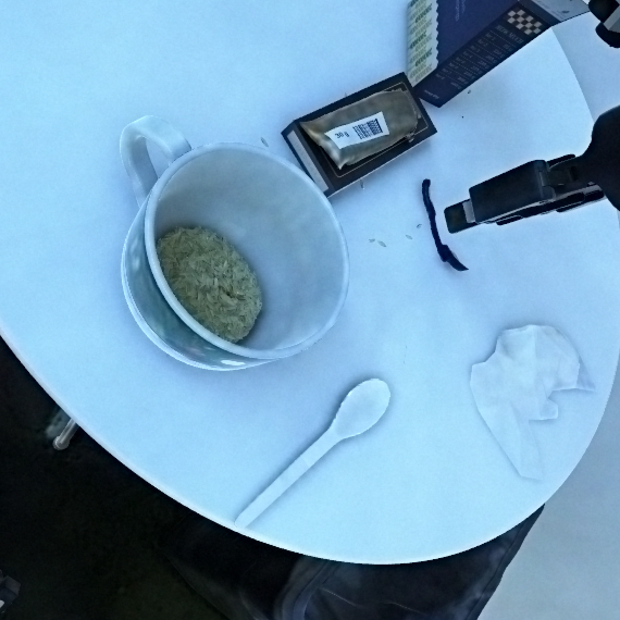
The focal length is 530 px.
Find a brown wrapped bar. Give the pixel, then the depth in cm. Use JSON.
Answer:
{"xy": [354, 139], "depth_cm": 41.1}

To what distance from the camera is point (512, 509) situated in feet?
1.528

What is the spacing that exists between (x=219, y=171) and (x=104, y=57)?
0.132m

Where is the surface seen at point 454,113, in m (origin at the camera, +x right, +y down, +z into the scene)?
(0.150, -0.203, 0.556)

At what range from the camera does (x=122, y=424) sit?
0.307m

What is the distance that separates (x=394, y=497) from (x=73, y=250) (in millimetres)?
285

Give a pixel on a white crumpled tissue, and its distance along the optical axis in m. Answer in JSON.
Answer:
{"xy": [503, 384], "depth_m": 0.490}

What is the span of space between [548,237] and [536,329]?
14.4 centimetres

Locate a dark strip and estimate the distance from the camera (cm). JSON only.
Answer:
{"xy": [448, 257], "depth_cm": 48.9}

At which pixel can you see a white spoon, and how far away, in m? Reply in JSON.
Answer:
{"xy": [355, 409], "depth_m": 0.396}

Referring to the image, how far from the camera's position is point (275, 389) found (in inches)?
14.46

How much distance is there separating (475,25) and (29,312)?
1.367 ft

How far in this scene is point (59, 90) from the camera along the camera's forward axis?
0.336m

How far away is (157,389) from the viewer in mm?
323

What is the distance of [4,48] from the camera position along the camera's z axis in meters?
0.324

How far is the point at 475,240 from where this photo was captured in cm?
52.7

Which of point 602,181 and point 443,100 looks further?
point 443,100

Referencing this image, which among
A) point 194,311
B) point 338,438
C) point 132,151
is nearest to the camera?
point 132,151

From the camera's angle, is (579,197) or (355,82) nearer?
(579,197)

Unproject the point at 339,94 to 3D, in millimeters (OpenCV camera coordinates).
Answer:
(26, -189, 472)

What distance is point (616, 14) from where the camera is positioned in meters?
0.289
